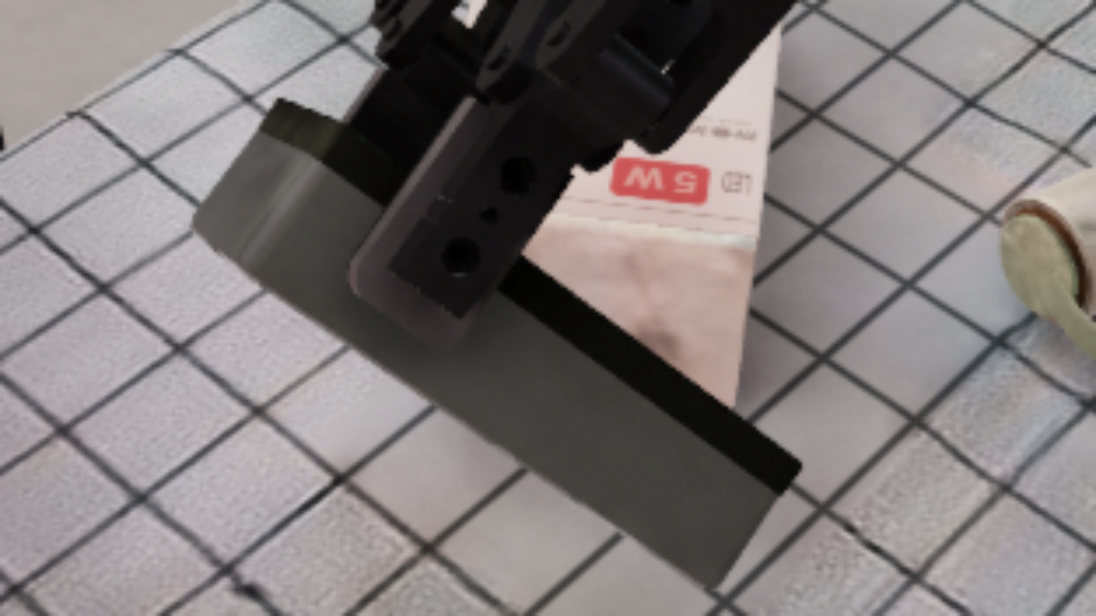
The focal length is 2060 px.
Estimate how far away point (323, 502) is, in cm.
62.5
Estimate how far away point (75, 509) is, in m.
0.619
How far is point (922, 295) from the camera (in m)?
0.694
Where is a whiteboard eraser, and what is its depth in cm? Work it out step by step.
Pixel: (653, 477)
Endpoints: (448, 412), (546, 273)
Size in the image = sqrt((546 - 448)^2 + (412 - 273)^2) = 170 px
Physical size ≈ 2.9 cm
Depth = focal length * physical size / size in the image = 2060 * 2.9 / 170 = 35.1 cm
